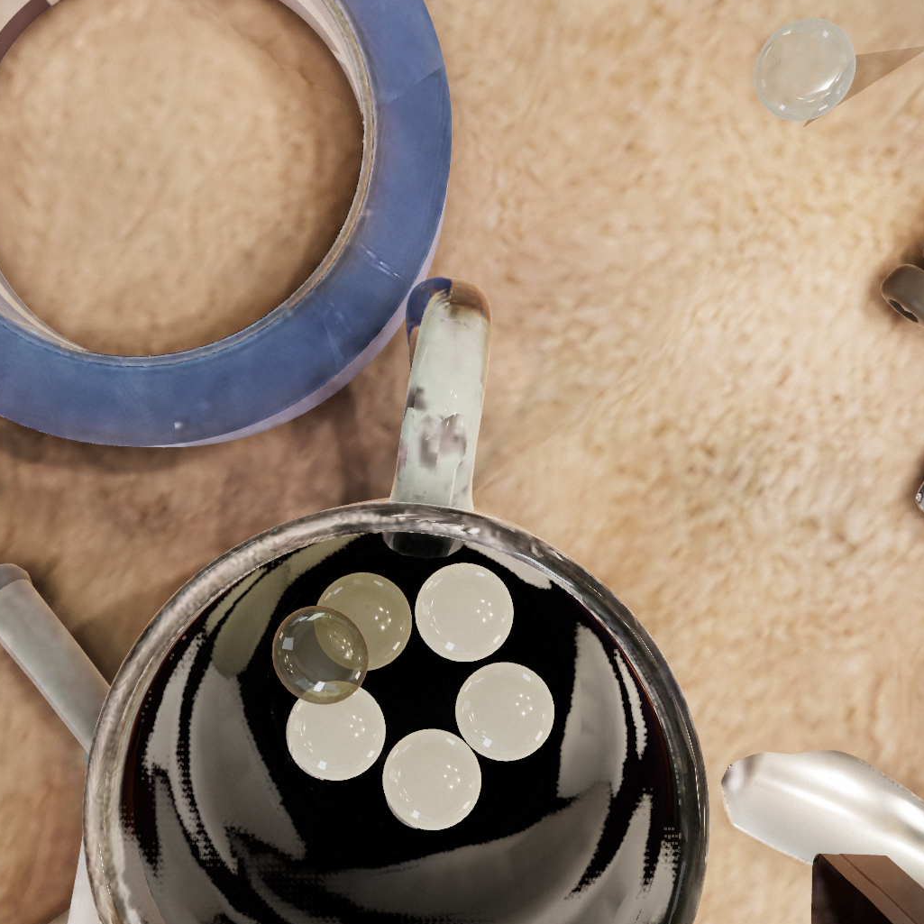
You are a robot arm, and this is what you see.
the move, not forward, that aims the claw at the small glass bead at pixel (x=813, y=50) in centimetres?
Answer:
8.0 cm right / 12.1 cm up
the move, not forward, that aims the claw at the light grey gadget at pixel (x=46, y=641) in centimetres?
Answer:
5.6 cm left / 1.5 cm up
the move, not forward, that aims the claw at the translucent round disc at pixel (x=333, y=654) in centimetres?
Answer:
0.7 cm left / 1.2 cm up
